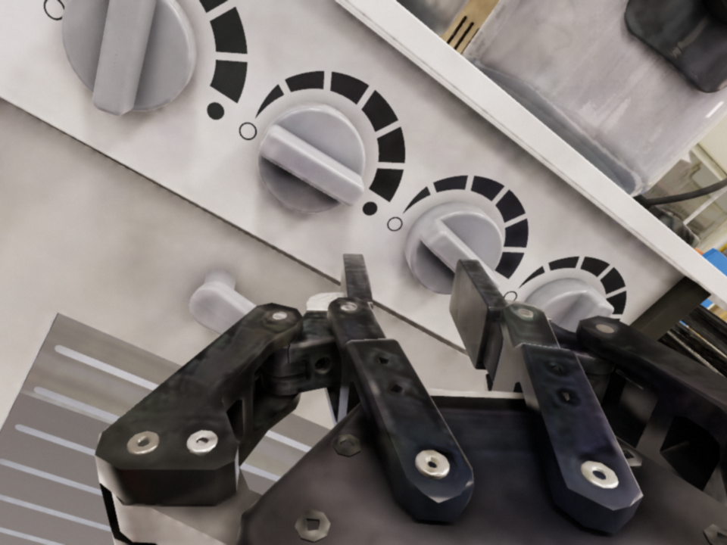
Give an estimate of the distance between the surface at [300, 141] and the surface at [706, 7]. 157 millimetres
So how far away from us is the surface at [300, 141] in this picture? 162 millimetres
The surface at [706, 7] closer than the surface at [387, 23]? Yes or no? No
